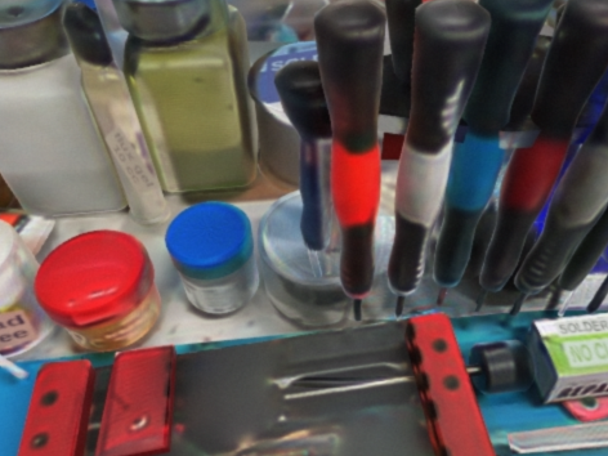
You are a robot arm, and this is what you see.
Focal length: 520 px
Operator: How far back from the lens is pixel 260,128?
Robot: approximately 23.8 cm
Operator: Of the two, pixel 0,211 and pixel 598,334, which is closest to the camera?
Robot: pixel 598,334
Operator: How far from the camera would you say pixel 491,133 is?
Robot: approximately 13.0 cm
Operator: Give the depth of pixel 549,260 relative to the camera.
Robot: approximately 15.9 cm
